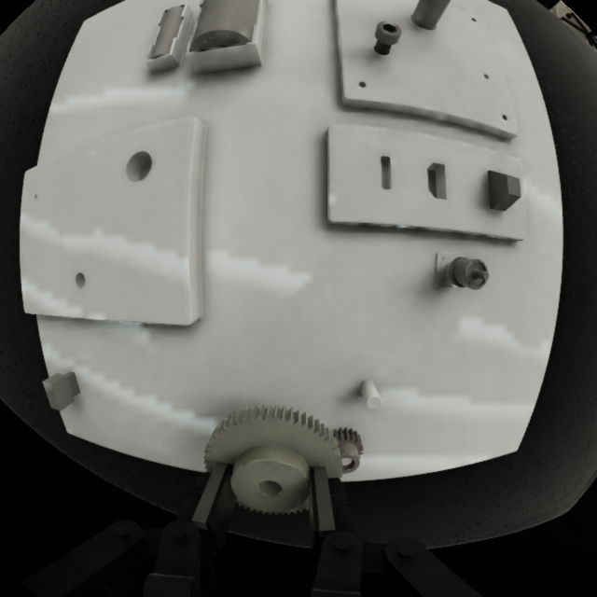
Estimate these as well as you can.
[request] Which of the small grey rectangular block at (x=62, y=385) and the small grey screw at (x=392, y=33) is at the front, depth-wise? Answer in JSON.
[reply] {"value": "small grey screw"}
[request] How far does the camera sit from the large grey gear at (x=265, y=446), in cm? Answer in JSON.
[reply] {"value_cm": 10.1}
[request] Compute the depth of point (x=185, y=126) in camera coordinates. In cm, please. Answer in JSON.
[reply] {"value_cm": 10.8}
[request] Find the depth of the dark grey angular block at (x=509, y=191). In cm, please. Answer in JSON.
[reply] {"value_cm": 9.7}
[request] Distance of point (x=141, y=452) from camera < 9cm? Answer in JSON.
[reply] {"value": false}
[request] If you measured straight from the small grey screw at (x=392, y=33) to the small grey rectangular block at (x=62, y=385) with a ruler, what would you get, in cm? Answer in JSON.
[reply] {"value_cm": 28.6}
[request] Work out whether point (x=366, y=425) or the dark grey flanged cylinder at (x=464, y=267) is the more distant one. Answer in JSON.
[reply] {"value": "point (x=366, y=425)"}
